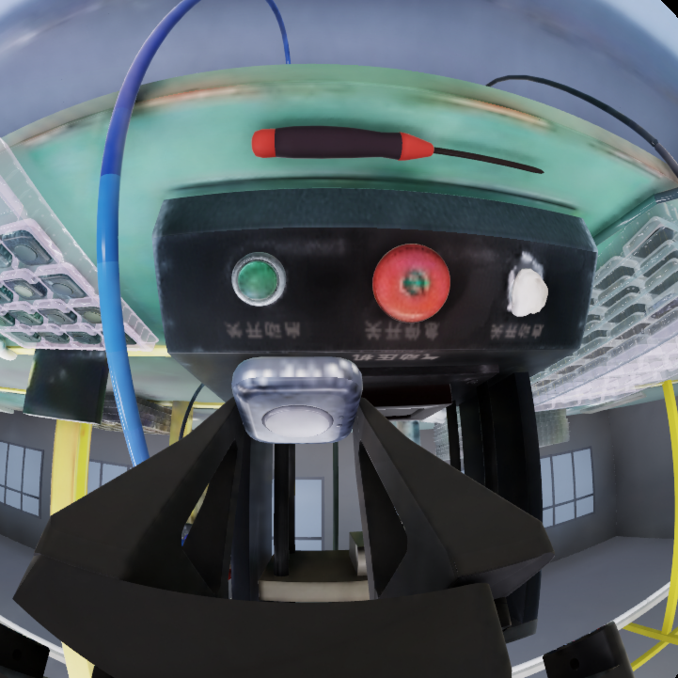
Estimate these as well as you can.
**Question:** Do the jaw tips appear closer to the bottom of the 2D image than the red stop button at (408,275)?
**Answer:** Yes

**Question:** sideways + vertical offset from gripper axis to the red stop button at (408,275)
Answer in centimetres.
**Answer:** 5.2 cm right and 2.7 cm up

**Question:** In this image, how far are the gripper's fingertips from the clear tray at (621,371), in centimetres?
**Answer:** Approx. 34.7 cm

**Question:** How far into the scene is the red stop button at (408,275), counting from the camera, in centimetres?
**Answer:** Approx. 15.6 cm

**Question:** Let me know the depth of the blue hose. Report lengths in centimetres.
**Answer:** Approx. 11.7 cm

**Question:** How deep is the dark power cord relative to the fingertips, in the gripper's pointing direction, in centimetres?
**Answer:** Approx. 9.0 cm

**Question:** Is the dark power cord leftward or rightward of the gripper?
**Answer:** Right

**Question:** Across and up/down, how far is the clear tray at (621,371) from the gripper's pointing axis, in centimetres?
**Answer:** 32.4 cm right and 7.0 cm down

